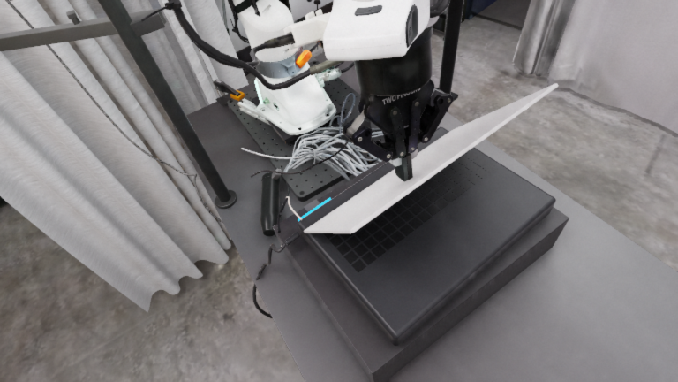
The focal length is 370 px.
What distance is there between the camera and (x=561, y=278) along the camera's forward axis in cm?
63.5

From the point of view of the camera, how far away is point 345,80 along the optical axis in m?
1.088

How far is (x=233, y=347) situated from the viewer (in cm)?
149.4

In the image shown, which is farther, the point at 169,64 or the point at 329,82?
the point at 169,64

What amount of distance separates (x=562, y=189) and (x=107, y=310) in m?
2.185

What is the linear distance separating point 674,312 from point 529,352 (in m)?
0.237

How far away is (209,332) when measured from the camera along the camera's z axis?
154.6 centimetres

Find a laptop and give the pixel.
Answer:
(398, 278)

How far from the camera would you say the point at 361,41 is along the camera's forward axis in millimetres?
272

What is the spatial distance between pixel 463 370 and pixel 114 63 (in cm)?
118.4

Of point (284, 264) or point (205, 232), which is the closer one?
point (284, 264)

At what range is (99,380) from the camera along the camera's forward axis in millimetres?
1472

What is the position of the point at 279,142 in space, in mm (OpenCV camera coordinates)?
(-148, -120, 927)

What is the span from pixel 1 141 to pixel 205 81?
22.25 inches

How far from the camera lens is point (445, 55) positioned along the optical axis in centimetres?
88.4

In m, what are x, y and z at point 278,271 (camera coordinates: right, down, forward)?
(-0.116, 0.154, 0.716)

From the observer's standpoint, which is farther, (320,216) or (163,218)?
(163,218)

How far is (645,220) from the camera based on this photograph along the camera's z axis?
5.394ft
